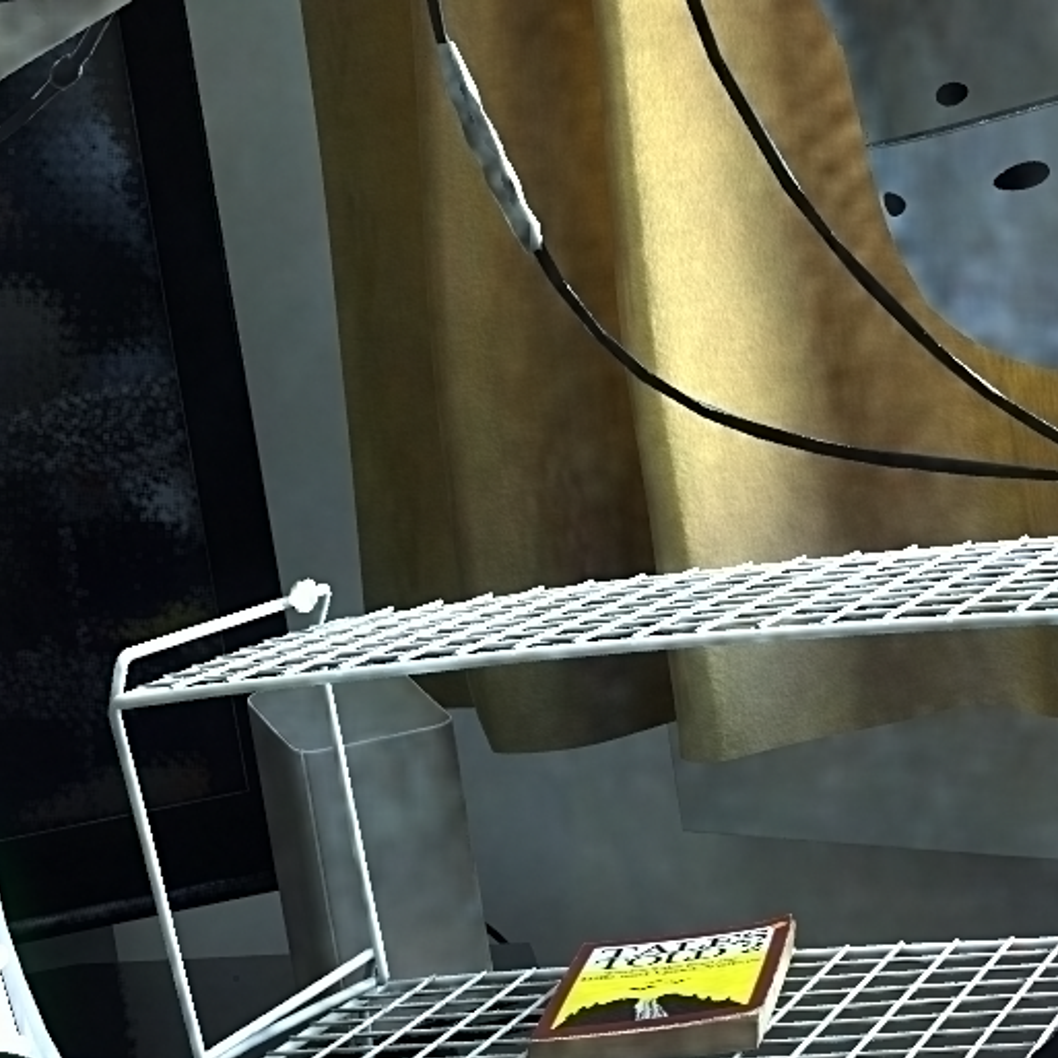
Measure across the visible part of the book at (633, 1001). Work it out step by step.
Actual size: about 11.1 cm
Endpoints: (542, 1014), (783, 980)
Size in pixels = sqrt((783 - 542)^2 + (1014 - 980)^2) = 243 px
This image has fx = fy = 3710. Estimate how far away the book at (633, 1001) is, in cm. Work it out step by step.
Distance from the camera = focal length * actual size / size in pixels = 3710 * 11.1 / 243 = 169.5 cm
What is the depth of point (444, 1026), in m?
2.182
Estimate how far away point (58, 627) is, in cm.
228.7
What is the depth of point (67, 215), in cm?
226.0
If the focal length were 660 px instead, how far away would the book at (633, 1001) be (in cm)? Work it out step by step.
Distance from the camera = focal length * actual size / size in pixels = 660 * 11.1 / 243 = 30.1 cm
